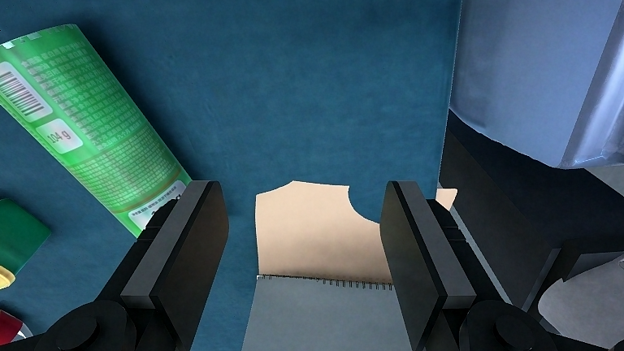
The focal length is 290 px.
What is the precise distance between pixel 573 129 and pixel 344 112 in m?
0.265

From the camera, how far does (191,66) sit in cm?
22.1

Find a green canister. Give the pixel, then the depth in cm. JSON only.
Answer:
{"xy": [103, 132], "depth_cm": 19.3}

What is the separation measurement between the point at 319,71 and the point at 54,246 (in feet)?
1.217

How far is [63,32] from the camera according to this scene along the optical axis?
0.176m

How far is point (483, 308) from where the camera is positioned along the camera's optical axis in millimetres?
47

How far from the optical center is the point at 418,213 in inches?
2.65

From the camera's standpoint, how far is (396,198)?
73 millimetres

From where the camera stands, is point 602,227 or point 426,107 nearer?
point 426,107

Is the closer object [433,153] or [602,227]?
[433,153]

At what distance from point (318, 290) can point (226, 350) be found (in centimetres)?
25.5

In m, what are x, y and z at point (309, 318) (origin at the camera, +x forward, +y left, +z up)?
(0.318, 0.003, -0.159)

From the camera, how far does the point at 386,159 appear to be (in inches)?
10.48

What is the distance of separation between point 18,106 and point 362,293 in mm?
349

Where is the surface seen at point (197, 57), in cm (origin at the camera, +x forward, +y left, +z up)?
(21.7, 8.6, 8.9)

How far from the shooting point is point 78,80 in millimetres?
180

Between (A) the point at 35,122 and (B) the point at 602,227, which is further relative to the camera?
(B) the point at 602,227

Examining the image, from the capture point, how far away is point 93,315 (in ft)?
0.151
